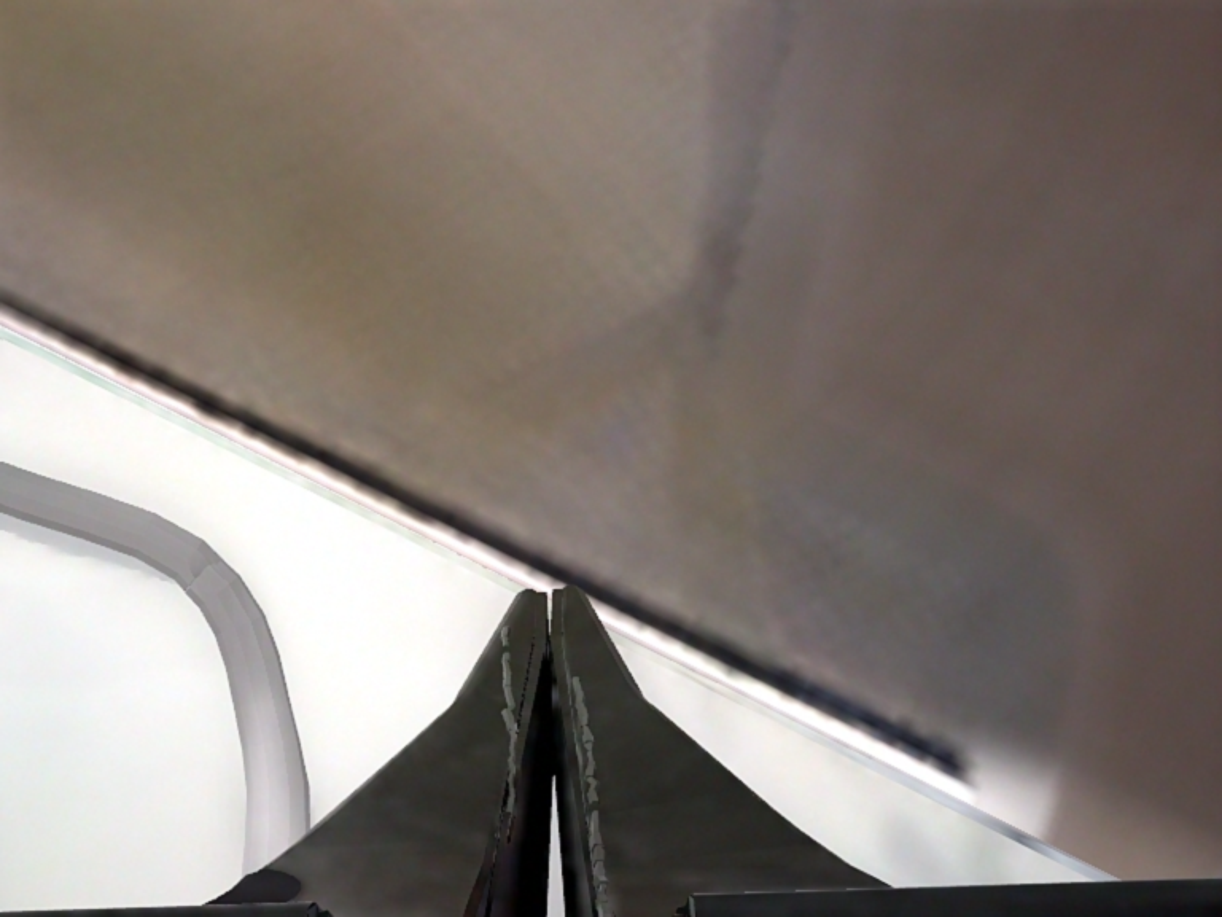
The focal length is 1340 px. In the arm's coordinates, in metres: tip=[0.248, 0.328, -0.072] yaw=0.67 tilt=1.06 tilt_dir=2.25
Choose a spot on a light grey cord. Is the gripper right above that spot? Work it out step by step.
Light grey cord: pixel (29, 499)
Going straight down, the gripper lands at: (550, 586)
Offset right in the picture ~ -0.056 m
Offset up in the picture ~ 0.011 m
Picture right, in the arm's axes = (cos(yaw), sin(yaw)) = (cos(0.67), sin(0.67)) = (0.784, 0.621)
Picture up, in the arm's axes = (-sin(yaw), cos(yaw)) = (-0.621, 0.784)
Move = offset right * picture right + offset up * picture up = -0.056 * (0.784, 0.621) + 0.011 * (-0.621, 0.784) = (-0.051, -0.026) m
Goal = tip + move = (0.248, 0.328) + (-0.051, -0.026) = (0.197, 0.302) m
Distance to move = sqrt((-0.051)**2 + (-0.026)**2) = 0.057 m
Lined up (within 0.02 m)? 0.057 >= 0.02, so no
